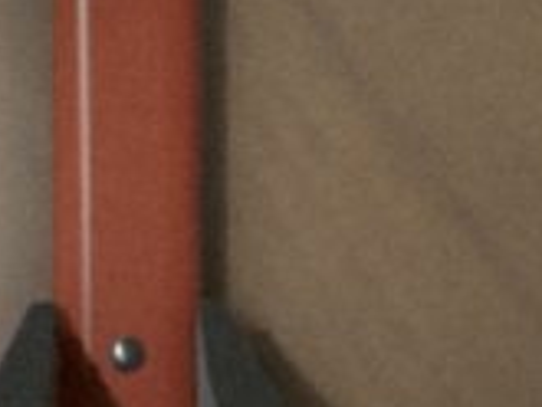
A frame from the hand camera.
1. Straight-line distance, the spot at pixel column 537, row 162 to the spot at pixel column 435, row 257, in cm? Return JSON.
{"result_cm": 1.7}
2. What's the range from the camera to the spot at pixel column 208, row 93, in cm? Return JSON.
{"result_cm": 14.8}
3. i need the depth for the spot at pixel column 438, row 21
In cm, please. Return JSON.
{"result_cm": 15.1}
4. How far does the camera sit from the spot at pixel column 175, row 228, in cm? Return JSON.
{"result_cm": 13.5}
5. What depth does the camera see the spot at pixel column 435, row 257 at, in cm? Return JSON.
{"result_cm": 15.0}
